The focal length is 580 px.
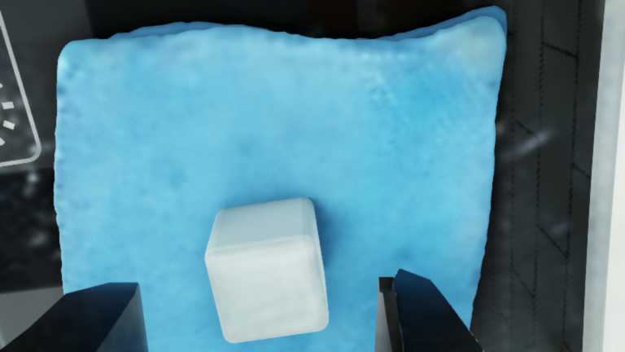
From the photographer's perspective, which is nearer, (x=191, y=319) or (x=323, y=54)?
(x=323, y=54)

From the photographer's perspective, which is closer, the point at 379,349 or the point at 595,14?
the point at 379,349

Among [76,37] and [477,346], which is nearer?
[477,346]

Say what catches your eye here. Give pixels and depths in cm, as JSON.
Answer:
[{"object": "block", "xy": [264, 280], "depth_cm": 12.4}]

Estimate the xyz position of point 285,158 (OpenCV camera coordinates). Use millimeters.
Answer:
(-7, -4, 140)

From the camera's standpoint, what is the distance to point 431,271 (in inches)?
6.04

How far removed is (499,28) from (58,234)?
0.401 feet

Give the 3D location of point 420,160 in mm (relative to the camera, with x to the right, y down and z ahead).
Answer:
(26, -4, 141)

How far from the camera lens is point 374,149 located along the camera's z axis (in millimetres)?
140

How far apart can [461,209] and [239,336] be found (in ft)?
0.208

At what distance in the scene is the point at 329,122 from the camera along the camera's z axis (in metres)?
0.137

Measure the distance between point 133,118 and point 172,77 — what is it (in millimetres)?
14

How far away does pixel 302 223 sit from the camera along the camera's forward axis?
5.05 inches

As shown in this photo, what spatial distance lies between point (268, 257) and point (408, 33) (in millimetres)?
61

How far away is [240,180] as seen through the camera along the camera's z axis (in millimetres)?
142

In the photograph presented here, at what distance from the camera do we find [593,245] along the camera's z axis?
0.161 meters

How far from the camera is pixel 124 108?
135 mm

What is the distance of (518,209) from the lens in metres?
0.156
